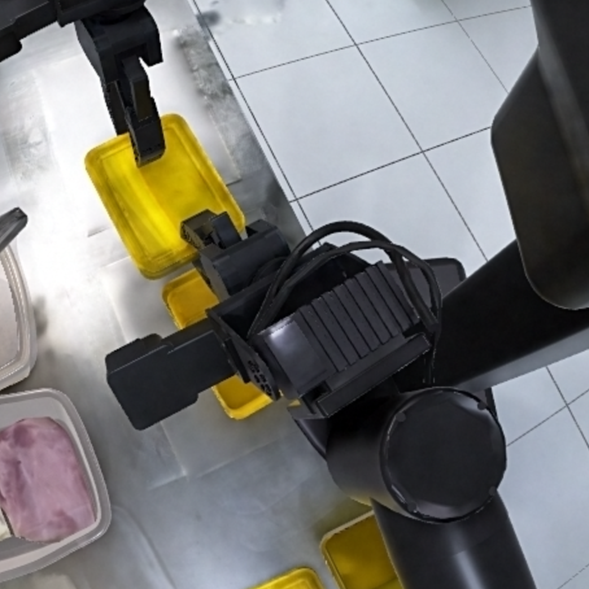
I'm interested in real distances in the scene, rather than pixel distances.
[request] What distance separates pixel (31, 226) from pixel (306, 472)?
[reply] 44.0 centimetres
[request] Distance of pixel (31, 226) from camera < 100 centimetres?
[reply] Yes
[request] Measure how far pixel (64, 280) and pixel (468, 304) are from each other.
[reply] 57.3 centimetres
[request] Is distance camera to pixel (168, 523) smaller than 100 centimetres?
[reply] Yes
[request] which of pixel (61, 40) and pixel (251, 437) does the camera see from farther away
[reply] Pixel (61, 40)
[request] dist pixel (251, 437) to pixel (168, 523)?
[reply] 13.5 centimetres
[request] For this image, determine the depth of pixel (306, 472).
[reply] 68.6 centimetres
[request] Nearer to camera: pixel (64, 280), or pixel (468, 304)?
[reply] Pixel (64, 280)
